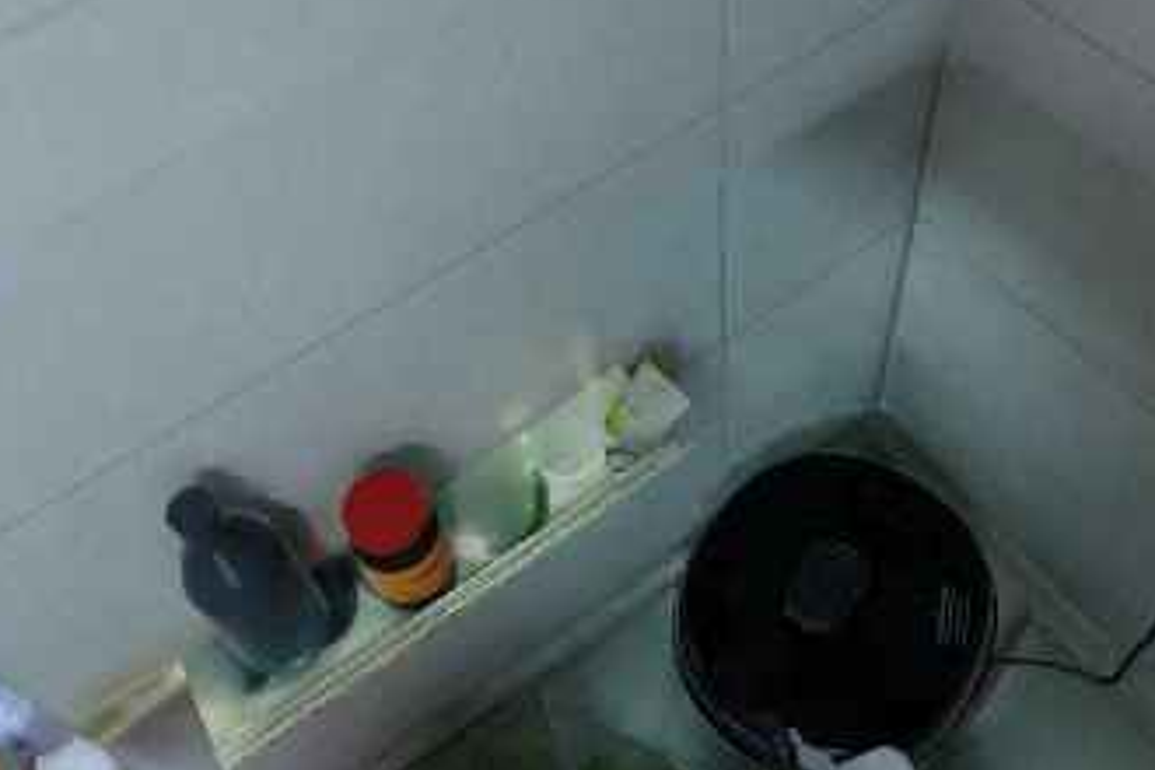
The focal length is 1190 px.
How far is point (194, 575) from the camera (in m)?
0.744
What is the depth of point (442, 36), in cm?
63.9
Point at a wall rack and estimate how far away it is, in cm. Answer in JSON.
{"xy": [481, 519], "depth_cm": 90.6}
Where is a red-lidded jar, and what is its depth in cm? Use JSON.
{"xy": [404, 558], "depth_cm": 79.9}
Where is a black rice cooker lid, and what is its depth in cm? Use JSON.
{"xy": [859, 593], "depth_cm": 103.5}
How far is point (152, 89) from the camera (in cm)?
55.5
